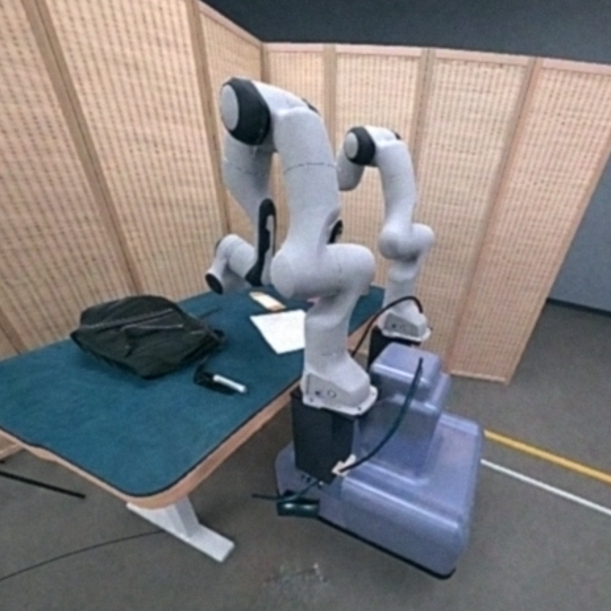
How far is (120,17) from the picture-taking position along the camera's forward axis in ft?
5.290

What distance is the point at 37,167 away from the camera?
1.566m

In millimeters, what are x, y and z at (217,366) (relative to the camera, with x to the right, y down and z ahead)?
(-234, 209, 984)

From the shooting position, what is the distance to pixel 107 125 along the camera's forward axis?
1.667 metres

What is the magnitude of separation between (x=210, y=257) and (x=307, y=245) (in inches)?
55.75

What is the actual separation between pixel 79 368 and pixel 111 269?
0.880 meters

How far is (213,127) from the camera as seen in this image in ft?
6.068

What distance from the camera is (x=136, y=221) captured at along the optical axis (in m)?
1.793

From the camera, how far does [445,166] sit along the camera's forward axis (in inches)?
68.72

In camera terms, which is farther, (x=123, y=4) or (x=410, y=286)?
(x=123, y=4)

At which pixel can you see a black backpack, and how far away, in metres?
(144, 346), 0.984 metres

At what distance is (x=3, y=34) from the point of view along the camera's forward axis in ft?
4.845

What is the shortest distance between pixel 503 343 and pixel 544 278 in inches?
18.95

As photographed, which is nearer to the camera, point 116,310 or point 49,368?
point 49,368

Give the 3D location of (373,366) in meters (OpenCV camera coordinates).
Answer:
(0.232, 0.206, 0.920)

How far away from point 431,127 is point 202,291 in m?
1.540

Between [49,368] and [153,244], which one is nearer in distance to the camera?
[49,368]

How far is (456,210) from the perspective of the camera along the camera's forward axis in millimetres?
1773

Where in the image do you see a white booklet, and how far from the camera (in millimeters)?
(289, 325), 1228 millimeters
